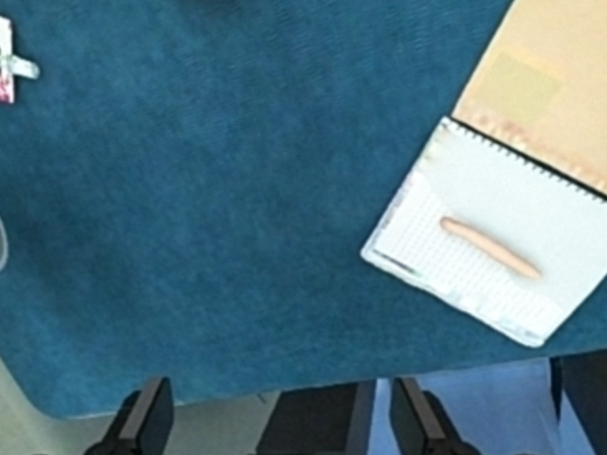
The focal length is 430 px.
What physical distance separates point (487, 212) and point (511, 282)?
0.255 ft

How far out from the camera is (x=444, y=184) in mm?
438

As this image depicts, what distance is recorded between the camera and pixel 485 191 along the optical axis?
1.413 feet

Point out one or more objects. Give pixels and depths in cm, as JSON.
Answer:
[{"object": "spiral notebook", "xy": [587, 98], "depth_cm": 40.2}]

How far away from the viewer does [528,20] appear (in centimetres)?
40.0

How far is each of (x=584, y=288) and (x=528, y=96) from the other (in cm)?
18.9

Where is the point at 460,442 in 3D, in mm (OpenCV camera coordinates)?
(46, 64, 116)

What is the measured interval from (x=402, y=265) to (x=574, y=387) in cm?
52.8

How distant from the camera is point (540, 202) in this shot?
0.42 meters

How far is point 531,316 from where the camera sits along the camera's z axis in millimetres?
446

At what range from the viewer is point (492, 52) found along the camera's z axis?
1.344 feet

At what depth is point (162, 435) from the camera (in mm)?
137

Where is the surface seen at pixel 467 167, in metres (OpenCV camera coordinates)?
(0.150, -0.044, 0.430)

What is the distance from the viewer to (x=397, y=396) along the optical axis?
0.15m

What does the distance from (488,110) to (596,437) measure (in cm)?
56.6
